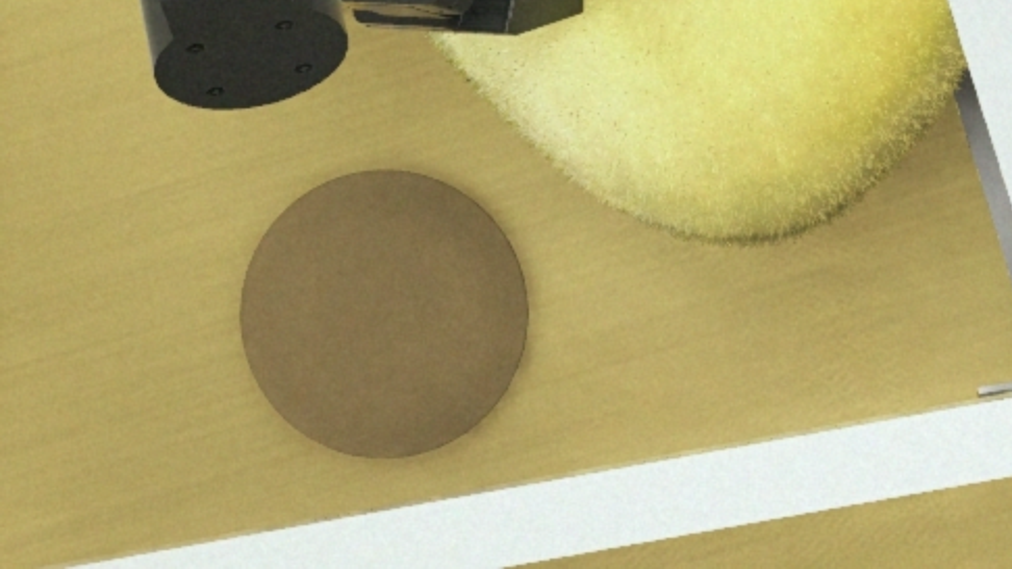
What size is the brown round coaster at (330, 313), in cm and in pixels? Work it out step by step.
Physical size ~ 10.1 cm
Edges: (282, 416), (485, 212)
Apparent size = sqrt((485 - 282)**2 + (416 - 212)**2) = 288 px
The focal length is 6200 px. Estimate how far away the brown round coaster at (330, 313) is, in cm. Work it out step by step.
Distance from the camera = focal length * physical size / apparent size = 6200 * 10.1 / 288 = 217.4 cm
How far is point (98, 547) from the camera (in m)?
2.19
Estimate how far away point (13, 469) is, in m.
2.19
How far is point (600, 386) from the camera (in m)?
2.19
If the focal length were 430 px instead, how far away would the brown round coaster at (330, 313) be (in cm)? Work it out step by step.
Distance from the camera = focal length * physical size / apparent size = 430 * 10.1 / 288 = 15.1 cm
